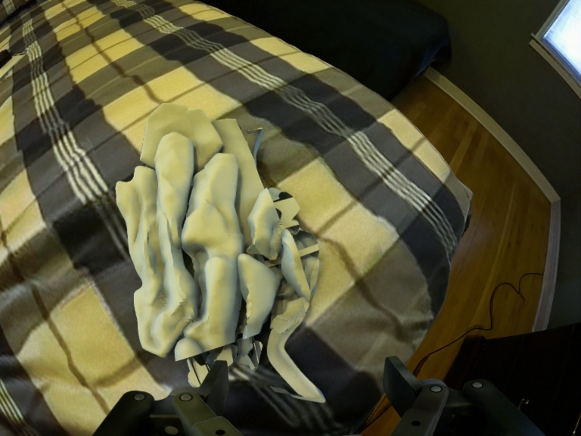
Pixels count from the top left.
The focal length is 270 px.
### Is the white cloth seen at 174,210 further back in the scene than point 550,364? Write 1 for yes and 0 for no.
0

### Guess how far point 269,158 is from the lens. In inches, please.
13.5 in

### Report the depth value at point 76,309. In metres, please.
0.222 m

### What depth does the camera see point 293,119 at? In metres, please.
0.383 m

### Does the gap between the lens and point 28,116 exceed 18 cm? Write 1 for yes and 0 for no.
1

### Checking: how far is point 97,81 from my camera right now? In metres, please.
0.358 m

